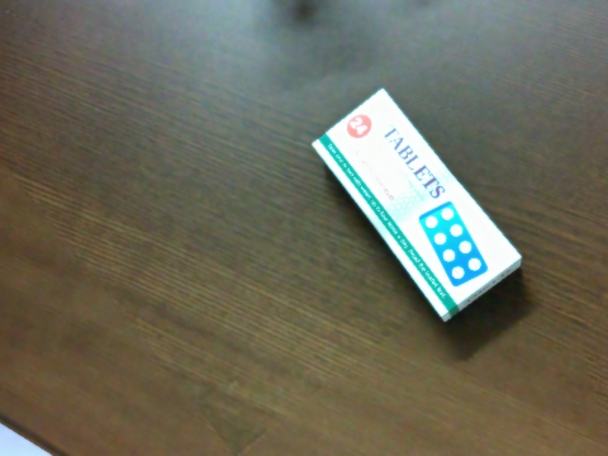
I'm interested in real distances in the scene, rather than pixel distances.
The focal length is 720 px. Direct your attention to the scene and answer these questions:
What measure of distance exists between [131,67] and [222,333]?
7.51 inches

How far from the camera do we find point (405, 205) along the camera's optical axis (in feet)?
1.240

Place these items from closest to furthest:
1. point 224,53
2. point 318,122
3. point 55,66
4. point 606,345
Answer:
point 606,345 < point 318,122 < point 224,53 < point 55,66

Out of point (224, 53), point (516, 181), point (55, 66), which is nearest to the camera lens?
point (516, 181)

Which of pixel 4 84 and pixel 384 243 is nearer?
pixel 384 243

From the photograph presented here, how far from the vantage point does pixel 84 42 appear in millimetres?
498

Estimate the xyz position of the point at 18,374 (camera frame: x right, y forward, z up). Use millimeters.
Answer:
(-181, 460, -93)

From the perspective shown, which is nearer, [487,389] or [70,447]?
[487,389]

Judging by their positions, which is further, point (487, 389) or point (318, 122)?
point (318, 122)

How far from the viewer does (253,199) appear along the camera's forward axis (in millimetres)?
435

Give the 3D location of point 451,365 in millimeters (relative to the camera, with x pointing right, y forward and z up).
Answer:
(79, 380, -73)

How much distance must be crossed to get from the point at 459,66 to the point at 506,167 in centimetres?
6.7

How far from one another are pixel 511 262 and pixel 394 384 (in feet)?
0.302

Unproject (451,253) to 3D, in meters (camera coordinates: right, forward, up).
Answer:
(0.076, 0.366, -0.013)

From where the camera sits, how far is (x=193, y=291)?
435mm

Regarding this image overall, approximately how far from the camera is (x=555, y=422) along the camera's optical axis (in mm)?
359

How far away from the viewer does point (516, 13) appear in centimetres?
40.9

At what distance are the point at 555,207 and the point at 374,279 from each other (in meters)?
0.106

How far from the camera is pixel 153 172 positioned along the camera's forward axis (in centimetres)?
46.0

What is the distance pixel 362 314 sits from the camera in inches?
15.77

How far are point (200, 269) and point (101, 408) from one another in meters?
0.103

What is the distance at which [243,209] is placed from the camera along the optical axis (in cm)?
43.6

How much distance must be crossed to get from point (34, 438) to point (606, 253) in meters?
0.352
